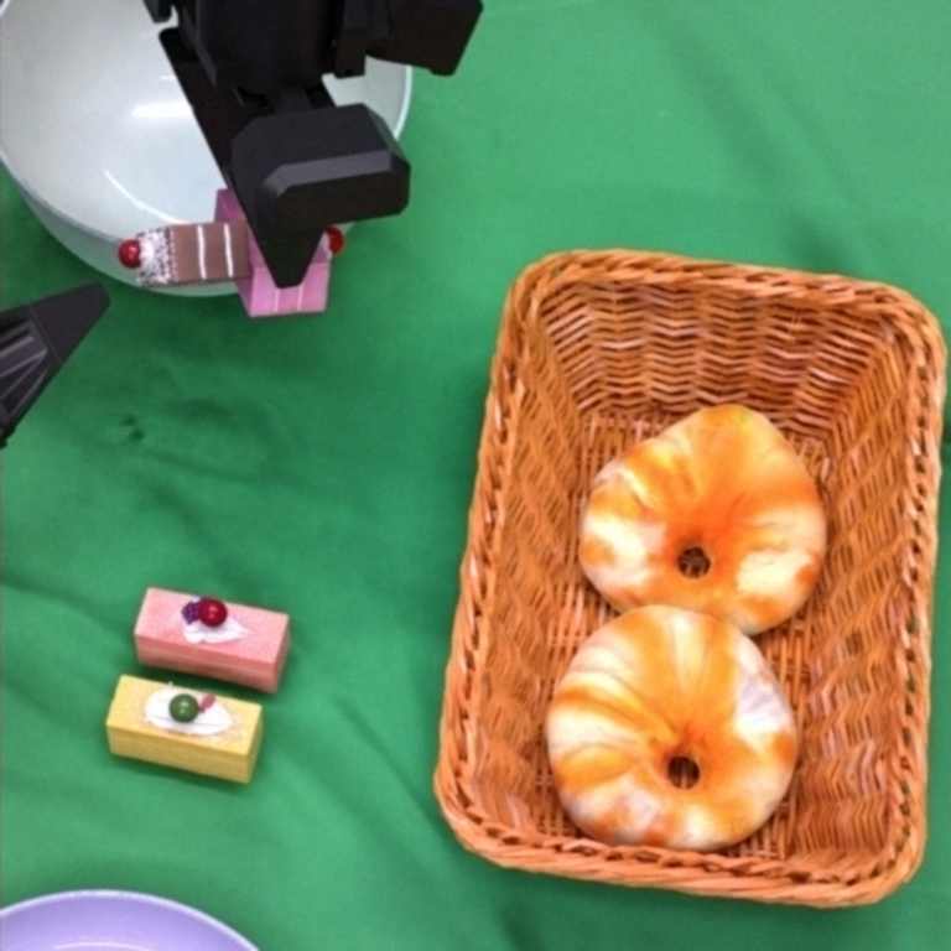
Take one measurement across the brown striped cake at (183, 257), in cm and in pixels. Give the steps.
Physical size: about 2.5 cm
Edge pixels: (181, 224), (185, 285)
Size in the image = sqrt((185 - 181)^2 + (285 - 224)^2) = 61 px
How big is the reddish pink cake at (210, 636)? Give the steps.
Physical size: about 6.8 cm
Edge pixels: (137, 620), (287, 654)
Size in the image = sqrt((287 - 137)^2 + (654 - 620)^2) = 154 px
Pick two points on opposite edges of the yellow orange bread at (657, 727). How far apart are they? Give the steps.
Physical size: about 10.9 cm
Edge pixels: (547, 717), (797, 740)
Size in the image = sqrt((797 - 547)^2 + (740 - 717)^2) = 251 px
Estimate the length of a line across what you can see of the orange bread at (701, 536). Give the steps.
Physical size: about 10.7 cm
Edge pixels: (600, 593), (809, 477)
Size in the image = sqrt((809 - 600)^2 + (593 - 477)^2) = 239 px
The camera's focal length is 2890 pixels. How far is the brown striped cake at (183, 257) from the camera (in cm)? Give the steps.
Depth = focal length * physical size / size in the image = 2890 * 2.5 / 61 = 118.4 cm
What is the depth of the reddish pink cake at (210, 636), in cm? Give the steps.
Depth = focal length * physical size / size in the image = 2890 * 6.8 / 154 = 127.6 cm
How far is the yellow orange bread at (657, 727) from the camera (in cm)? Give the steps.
Depth = focal length * physical size / size in the image = 2890 * 10.9 / 251 = 125.5 cm
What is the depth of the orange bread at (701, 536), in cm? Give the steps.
Depth = focal length * physical size / size in the image = 2890 * 10.7 / 239 = 129.4 cm
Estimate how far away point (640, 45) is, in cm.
146.9
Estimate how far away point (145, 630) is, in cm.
126.4
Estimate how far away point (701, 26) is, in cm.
147.6
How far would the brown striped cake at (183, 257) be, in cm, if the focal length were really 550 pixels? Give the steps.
Depth = focal length * physical size / size in the image = 550 * 2.5 / 61 = 22.5 cm
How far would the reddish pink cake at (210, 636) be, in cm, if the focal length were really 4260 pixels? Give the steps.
Depth = focal length * physical size / size in the image = 4260 * 6.8 / 154 = 188.1 cm
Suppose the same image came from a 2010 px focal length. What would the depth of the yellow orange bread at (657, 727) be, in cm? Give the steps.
Depth = focal length * physical size / size in the image = 2010 * 10.9 / 251 = 87.3 cm
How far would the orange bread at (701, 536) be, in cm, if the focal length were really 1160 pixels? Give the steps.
Depth = focal length * physical size / size in the image = 1160 * 10.7 / 239 = 51.9 cm
